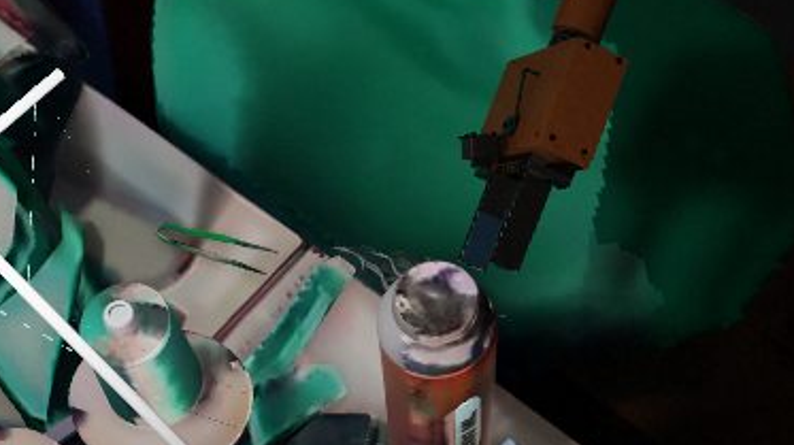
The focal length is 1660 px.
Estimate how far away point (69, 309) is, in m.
1.374
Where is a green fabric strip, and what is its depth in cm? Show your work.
Position in the image: (296, 388)
Edge pixels: (266, 337), (342, 395)
Span in pixels = √((342 − 266)² + (395 − 337)²) = 96 px
True span ≈ 8.7 cm
Distance = focal length × true span / span in pixels = 1660 × 8.7 / 96 = 150.4 cm
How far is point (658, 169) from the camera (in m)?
1.704
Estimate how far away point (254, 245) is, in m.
1.499
